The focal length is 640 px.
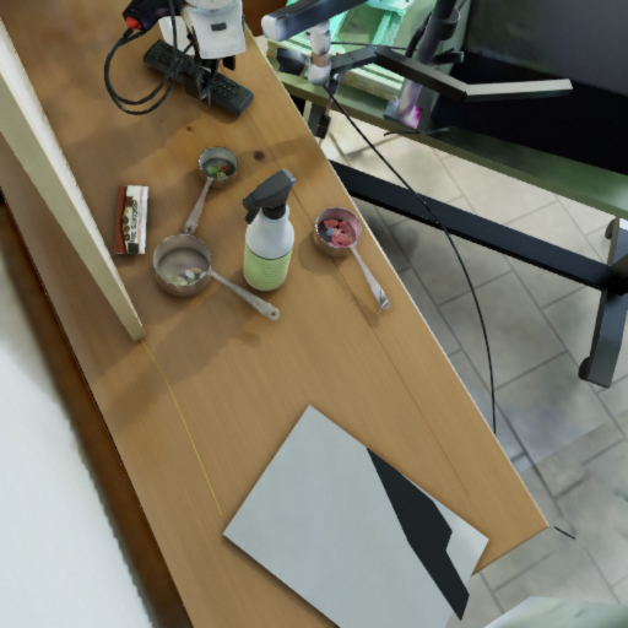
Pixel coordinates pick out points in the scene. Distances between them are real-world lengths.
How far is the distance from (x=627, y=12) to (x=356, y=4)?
59.8 centimetres

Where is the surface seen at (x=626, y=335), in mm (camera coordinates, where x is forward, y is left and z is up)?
(2055, -1001, -69)

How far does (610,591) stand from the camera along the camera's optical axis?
5.755 ft

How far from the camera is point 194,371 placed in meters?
0.914

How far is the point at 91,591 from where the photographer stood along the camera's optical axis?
549mm

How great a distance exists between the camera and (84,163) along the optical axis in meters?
1.011

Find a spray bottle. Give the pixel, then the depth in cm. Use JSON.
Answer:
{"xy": [272, 243], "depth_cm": 84.8}

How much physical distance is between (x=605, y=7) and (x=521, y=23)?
0.179 meters

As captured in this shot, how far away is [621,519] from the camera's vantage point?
1.832 meters

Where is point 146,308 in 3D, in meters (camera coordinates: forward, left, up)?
(0.938, 0.245, 0.008)

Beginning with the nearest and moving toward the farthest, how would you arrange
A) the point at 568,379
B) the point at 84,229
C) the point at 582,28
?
the point at 84,229 < the point at 582,28 < the point at 568,379

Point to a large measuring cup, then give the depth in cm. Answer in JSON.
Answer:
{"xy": [187, 250], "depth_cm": 97.9}

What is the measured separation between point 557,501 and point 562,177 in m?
1.004

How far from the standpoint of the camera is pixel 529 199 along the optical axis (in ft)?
7.212

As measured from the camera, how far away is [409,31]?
1.348 metres

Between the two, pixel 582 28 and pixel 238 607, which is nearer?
pixel 238 607

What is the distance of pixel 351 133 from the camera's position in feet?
7.211

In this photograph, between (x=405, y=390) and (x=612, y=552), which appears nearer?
(x=405, y=390)

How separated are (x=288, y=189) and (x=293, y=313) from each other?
9.83 inches
